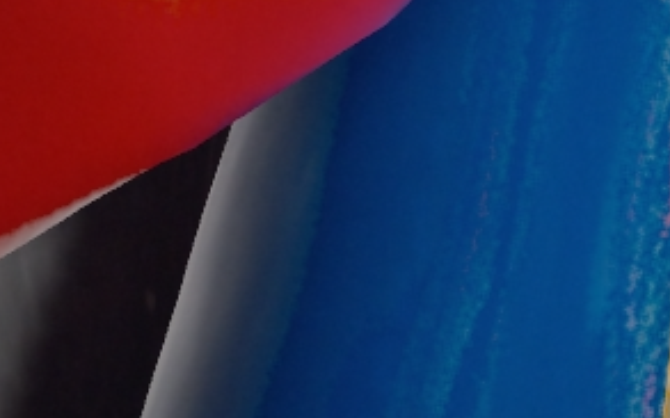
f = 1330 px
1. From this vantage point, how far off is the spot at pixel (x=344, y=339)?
7.3 centimetres.
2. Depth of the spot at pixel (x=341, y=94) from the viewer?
8.2 centimetres.
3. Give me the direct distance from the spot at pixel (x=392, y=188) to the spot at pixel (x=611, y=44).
1.9 centimetres.
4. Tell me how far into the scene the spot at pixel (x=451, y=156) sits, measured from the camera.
7.8 centimetres.
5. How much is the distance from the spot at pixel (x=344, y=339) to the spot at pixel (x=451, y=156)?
1.3 centimetres.
